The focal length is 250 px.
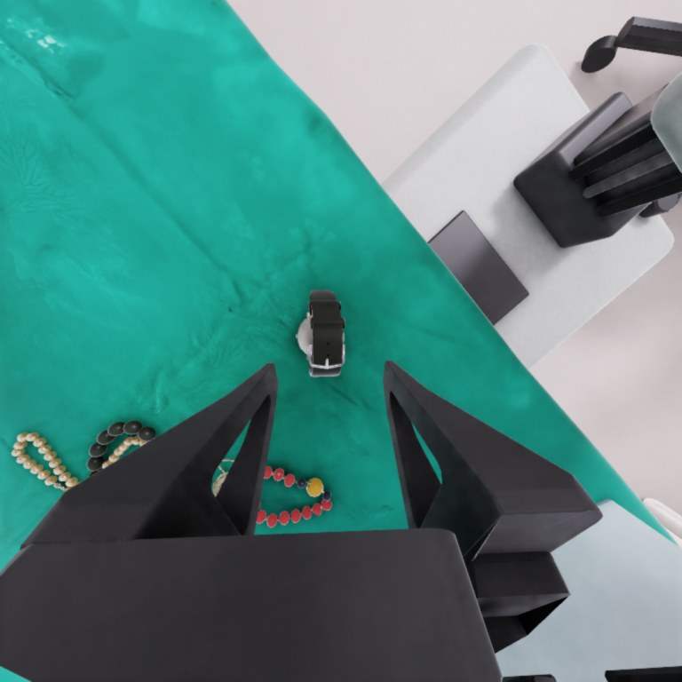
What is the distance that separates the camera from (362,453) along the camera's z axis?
8.94 inches

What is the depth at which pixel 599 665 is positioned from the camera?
6.13 inches

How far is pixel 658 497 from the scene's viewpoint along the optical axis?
749 mm

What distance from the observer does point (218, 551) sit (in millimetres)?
37

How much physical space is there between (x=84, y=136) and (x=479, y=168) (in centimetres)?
51.7

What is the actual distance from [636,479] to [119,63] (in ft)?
4.381

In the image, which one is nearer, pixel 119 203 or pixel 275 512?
pixel 119 203

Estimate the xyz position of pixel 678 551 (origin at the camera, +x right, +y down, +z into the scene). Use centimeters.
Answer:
(25.4, 15.9, 18.6)

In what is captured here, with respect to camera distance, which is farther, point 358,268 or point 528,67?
point 528,67

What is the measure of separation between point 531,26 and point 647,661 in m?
1.043

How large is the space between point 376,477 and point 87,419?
263 millimetres

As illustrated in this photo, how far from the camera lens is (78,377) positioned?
0.686 ft

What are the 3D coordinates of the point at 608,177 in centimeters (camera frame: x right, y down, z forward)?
(35.9, -22.0, 33.0)

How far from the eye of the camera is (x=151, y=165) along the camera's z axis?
0.186 m

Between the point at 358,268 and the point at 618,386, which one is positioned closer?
the point at 358,268

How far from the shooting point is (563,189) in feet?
1.217

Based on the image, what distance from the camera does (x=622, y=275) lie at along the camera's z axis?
459mm
